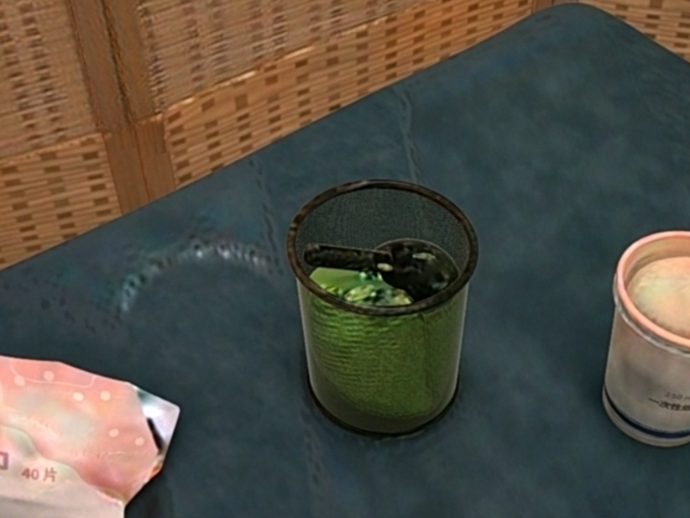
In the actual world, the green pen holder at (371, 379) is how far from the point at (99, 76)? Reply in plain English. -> Around 44.0cm.
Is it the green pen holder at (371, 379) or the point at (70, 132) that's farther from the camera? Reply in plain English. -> That would be the point at (70, 132).
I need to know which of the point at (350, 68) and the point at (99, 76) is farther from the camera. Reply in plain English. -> Looks like the point at (350, 68).
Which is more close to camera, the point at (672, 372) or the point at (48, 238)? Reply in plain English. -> The point at (672, 372) is closest.
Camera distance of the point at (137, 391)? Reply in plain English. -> It's 48.3cm away.
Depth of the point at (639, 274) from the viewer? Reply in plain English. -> Around 46.3cm.
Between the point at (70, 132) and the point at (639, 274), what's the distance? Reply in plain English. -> 53.0cm or so.
